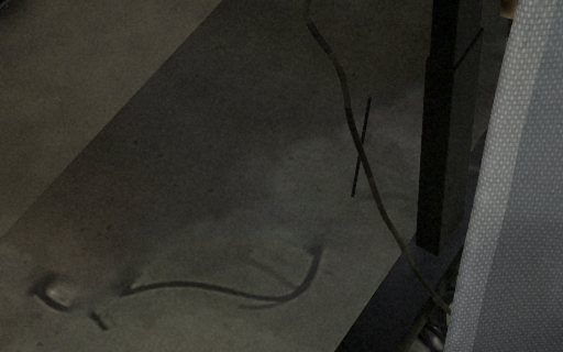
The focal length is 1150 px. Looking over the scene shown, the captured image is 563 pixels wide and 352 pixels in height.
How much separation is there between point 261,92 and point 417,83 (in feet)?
0.85

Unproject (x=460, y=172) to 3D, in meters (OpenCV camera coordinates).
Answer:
(0.236, -0.005, 1.519)

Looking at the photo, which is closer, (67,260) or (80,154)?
(67,260)

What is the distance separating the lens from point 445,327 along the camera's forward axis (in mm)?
1566

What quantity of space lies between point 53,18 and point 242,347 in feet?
2.59

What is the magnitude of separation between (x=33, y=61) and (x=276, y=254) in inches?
24.06

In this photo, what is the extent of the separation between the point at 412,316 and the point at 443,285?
7.1cm

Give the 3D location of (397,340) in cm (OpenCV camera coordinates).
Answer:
(15.3, 21.7, 151.7)

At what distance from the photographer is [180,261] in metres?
1.71

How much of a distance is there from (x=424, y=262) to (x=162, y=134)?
0.52 m

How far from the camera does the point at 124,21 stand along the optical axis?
6.749ft

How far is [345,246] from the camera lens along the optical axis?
1.71 metres

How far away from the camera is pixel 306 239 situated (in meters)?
1.72

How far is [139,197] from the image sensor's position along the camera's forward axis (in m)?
1.79

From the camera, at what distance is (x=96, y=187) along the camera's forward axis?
5.946 feet

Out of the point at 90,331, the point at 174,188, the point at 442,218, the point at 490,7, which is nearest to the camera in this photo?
the point at 442,218

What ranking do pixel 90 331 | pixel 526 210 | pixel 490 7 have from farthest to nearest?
pixel 490 7 → pixel 90 331 → pixel 526 210

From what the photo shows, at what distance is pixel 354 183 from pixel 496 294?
326 millimetres

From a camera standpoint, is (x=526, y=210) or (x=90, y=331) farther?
(x=90, y=331)

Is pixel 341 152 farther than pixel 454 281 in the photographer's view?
Yes

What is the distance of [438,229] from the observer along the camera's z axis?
5.079 feet

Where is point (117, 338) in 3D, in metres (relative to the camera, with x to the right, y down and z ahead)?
(-0.233, 0.230, 1.630)

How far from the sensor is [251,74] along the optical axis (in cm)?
195.0
